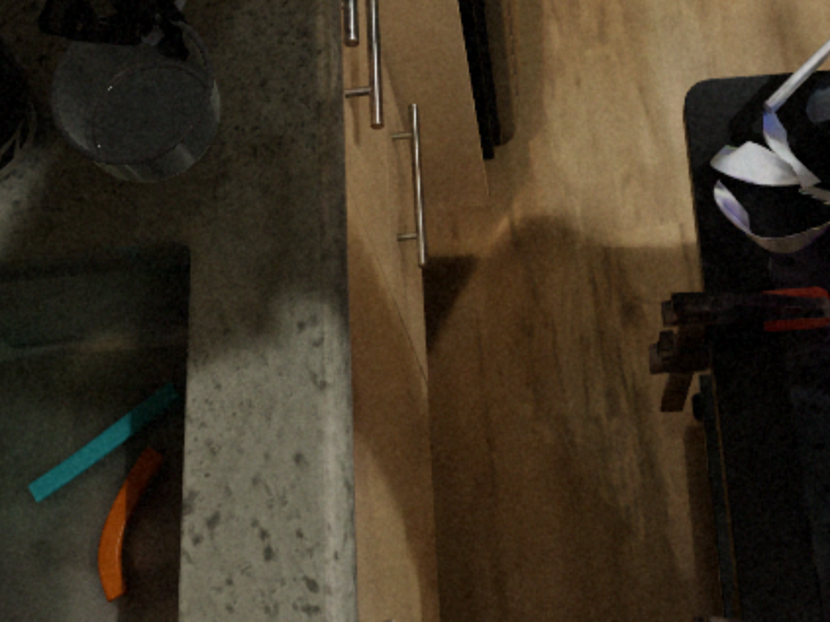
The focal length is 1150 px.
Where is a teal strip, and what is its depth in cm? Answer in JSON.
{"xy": [146, 409], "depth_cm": 83.2}
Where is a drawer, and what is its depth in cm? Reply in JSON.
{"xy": [411, 218], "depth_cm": 144.8}
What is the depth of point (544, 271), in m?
1.63
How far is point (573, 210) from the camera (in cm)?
166.4
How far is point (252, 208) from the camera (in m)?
0.72
